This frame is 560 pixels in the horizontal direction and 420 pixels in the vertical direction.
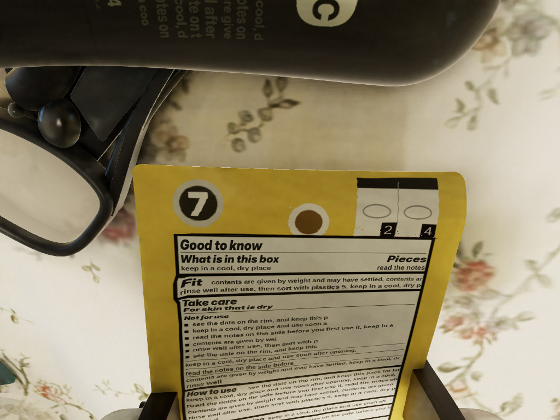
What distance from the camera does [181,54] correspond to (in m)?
0.103

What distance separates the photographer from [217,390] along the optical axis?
0.120m

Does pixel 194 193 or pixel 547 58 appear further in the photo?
pixel 547 58

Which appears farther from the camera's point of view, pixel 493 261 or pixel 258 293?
pixel 493 261

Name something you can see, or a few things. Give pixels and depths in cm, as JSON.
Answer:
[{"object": "yellow package", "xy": [299, 327], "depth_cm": 11.3}]

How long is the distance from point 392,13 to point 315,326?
0.261ft

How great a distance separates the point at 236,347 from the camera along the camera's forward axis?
0.113 metres

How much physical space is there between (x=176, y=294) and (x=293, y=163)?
0.067m

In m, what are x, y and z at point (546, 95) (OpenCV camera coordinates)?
(0.086, -0.037, 0.137)

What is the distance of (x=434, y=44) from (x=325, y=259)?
0.195ft

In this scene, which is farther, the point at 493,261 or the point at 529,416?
the point at 529,416

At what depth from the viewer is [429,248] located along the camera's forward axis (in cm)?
10.3

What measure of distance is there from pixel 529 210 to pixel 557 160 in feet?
0.064

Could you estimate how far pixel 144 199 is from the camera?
9.3cm

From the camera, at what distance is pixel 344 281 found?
107 millimetres

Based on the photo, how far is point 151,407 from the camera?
11.0 centimetres

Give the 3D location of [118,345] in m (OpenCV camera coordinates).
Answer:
(-0.074, 0.063, 0.195)

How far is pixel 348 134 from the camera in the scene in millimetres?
144
